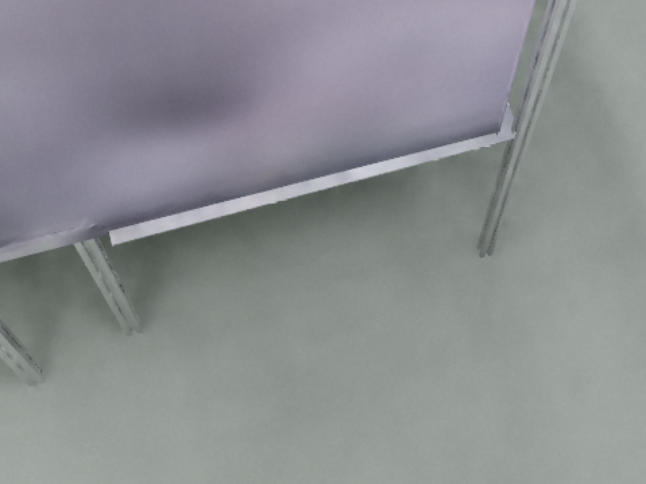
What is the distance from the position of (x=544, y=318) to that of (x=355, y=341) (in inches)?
17.45

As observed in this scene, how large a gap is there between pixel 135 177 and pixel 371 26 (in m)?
0.508

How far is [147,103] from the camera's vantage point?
5.956 ft

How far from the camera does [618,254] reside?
294.0 cm

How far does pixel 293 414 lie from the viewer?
2.816 metres

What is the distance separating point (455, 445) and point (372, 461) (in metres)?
0.188

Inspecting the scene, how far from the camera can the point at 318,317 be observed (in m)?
2.895

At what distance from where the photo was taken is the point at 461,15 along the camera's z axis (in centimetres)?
182.6

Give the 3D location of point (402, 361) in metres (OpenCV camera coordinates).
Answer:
(0.183, 0.276, 2.855)

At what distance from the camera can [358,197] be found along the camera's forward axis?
9.841 feet

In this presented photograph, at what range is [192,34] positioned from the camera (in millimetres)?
1669

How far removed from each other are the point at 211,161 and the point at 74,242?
33.8cm

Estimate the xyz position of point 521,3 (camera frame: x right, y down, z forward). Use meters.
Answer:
(0.299, -0.361, 1.841)

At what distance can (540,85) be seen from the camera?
6.782 feet

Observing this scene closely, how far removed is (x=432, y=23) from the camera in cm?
182.5

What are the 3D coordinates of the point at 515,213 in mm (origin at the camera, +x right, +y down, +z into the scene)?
(466, -69, 2980)
